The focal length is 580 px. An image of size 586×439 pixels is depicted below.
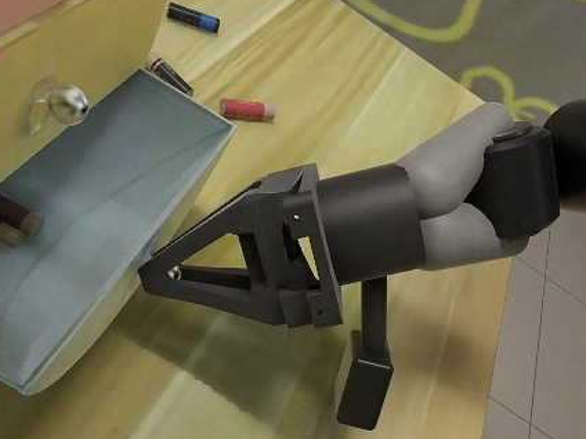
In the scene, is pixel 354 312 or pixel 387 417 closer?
pixel 387 417

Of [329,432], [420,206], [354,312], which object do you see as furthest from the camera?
[354,312]

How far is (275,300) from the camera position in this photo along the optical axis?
0.919ft

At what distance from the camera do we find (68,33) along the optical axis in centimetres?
25.3

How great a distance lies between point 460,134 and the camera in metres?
0.293

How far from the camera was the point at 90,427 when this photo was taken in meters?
0.300

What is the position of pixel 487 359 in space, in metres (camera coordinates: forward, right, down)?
(0.461, 0.158, 0.114)

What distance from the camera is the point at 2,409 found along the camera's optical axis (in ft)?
0.945

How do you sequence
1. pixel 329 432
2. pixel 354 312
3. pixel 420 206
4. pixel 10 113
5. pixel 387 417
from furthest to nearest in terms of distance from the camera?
1. pixel 354 312
2. pixel 387 417
3. pixel 329 432
4. pixel 420 206
5. pixel 10 113

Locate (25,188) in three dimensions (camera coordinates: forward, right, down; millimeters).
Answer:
(351, -161, -18)

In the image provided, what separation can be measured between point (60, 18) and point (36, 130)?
2.29 inches

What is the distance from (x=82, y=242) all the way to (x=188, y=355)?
94 mm

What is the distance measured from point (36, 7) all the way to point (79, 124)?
0.152 metres

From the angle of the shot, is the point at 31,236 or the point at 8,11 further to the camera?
the point at 31,236

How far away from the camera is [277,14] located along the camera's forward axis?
2.165 feet

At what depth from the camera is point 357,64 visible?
0.669m

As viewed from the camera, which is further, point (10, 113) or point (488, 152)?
point (488, 152)

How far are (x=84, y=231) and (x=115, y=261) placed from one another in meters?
0.027

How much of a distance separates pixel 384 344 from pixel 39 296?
189 millimetres

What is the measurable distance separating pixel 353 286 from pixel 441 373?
0.307ft

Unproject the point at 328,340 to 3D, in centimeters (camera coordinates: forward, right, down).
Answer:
(40.4, 2.5, 8.6)

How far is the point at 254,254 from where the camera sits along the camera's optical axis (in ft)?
0.938

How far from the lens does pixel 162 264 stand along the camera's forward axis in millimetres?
298
